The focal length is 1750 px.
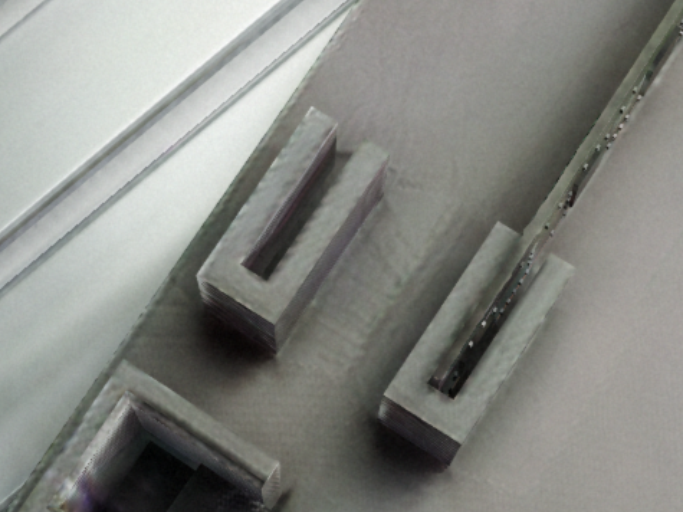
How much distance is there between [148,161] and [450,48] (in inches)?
2.44

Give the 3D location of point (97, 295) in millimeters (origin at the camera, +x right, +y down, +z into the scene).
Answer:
(-45, 7, 321)

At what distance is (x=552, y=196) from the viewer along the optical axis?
28.8 centimetres

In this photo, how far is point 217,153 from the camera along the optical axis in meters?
0.329

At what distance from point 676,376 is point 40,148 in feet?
0.402

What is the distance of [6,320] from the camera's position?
0.320 meters

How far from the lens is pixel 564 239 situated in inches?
12.51

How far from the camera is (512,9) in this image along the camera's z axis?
32.9 cm

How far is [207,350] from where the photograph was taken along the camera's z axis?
0.311 m

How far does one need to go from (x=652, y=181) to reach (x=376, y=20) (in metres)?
0.058

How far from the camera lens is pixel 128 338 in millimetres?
312

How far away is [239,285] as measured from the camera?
0.289 meters

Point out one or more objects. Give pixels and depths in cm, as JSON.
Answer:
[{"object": "green ram stick", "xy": [613, 118], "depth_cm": 29.9}]

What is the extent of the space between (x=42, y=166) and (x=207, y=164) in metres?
0.031

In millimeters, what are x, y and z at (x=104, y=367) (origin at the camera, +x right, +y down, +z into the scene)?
(-42, 20, 310)
